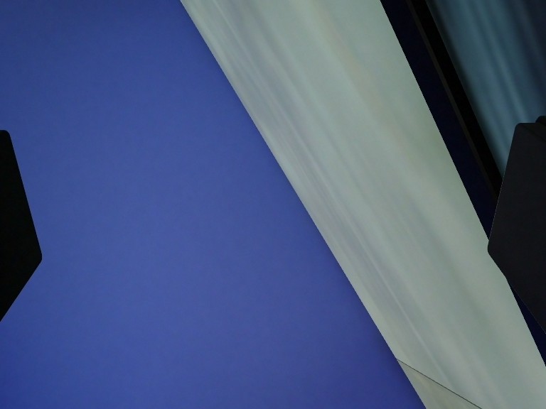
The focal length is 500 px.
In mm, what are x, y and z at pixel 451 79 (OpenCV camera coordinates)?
(65, -45, 182)

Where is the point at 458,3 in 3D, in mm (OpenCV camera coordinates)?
(60, -65, 162)

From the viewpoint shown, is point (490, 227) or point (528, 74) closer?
point (528, 74)

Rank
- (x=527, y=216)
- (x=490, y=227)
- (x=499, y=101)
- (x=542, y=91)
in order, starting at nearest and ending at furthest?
(x=527, y=216), (x=542, y=91), (x=499, y=101), (x=490, y=227)

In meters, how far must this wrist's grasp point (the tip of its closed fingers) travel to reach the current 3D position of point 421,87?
0.142

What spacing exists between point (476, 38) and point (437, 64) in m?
0.019

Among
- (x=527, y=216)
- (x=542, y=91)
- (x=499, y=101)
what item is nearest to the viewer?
(x=527, y=216)

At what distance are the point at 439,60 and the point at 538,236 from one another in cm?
12.9

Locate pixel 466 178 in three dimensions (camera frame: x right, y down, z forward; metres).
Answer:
(0.079, -0.011, 0.203)

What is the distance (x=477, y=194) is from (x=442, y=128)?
0.100ft

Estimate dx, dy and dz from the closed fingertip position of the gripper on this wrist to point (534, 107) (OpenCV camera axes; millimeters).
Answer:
(83, -29, 79)

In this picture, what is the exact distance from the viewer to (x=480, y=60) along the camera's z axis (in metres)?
0.168

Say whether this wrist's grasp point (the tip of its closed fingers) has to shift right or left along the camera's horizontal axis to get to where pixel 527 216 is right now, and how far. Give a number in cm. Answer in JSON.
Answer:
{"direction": "right", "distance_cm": 3.6}

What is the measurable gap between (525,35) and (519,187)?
3.72 inches

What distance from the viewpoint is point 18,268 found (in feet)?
0.240

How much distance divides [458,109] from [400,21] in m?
0.039

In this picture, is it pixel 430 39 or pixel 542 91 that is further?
pixel 430 39

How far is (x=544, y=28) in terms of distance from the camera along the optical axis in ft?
0.450

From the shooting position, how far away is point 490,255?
8.1 centimetres

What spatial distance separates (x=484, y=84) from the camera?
17.2 cm

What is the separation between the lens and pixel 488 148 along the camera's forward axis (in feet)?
0.620

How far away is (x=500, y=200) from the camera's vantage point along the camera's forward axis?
77mm

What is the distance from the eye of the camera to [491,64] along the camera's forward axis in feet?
0.537

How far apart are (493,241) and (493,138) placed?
0.385 feet

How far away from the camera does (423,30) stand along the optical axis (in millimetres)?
178
